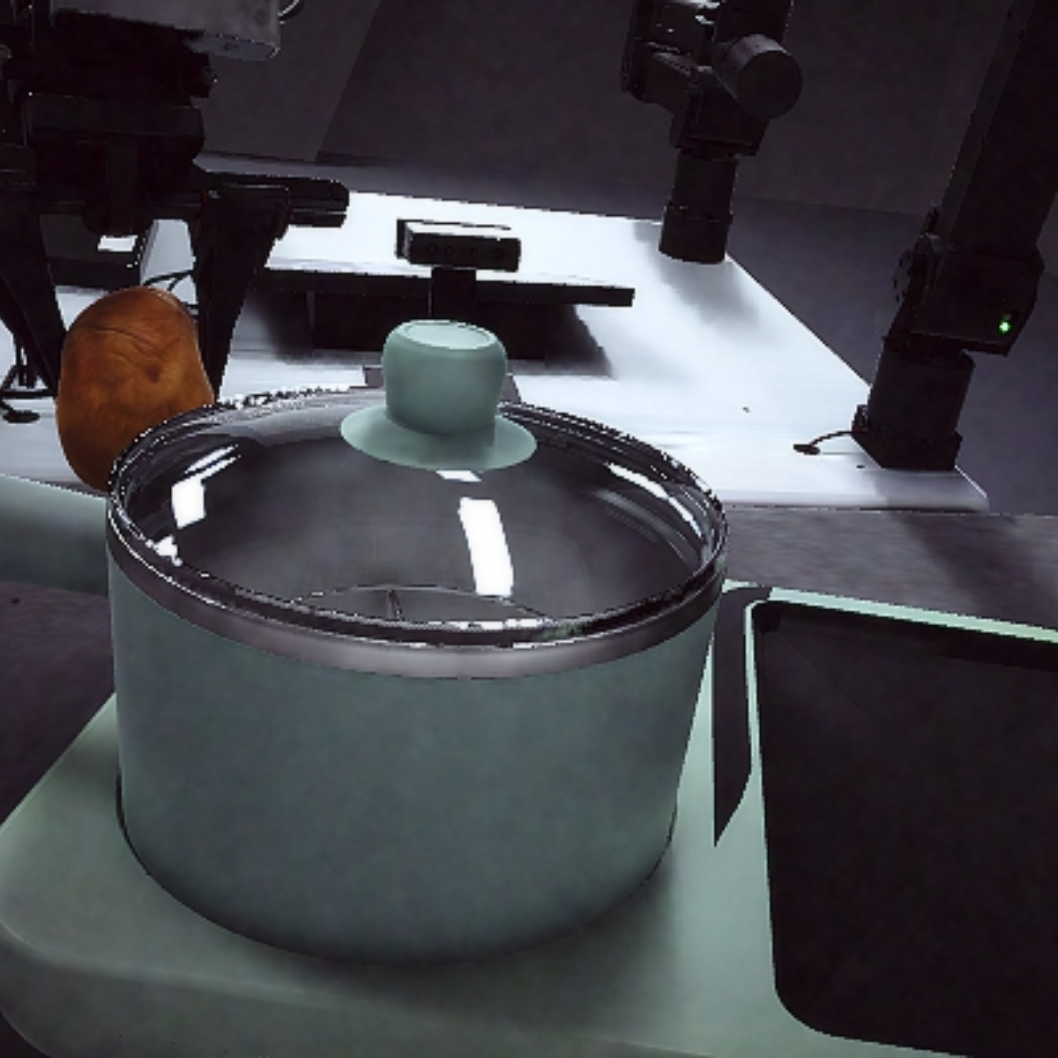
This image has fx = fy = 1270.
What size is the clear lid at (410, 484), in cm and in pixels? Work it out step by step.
Actual span ~ 15.4 cm
Endpoints: (108, 484), (703, 484)
Apparent span = 703 - 108 = 595 px
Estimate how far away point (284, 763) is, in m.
0.276
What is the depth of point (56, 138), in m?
0.438
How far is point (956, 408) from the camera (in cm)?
82.7
